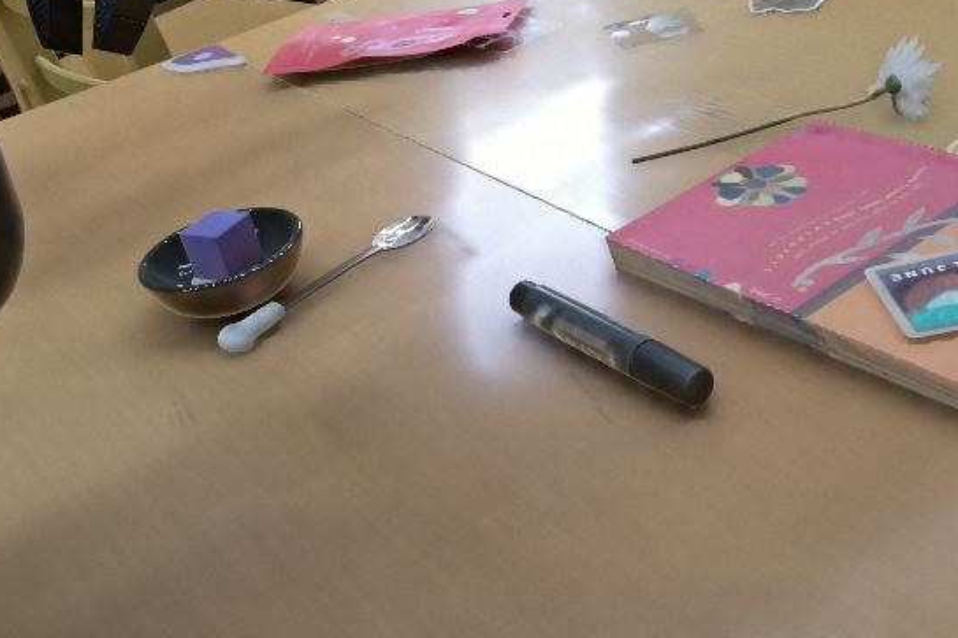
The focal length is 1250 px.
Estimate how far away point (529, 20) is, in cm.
102.0
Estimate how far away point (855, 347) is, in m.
0.529
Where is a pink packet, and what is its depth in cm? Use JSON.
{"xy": [445, 27], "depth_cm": 100.2}
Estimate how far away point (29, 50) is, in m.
1.686
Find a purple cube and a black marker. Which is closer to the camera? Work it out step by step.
Purple cube: at (211, 248), depth: about 67.5 cm
Black marker: at (605, 338), depth: about 56.2 cm
Comparison: 56.2 < 67.5
Answer: black marker
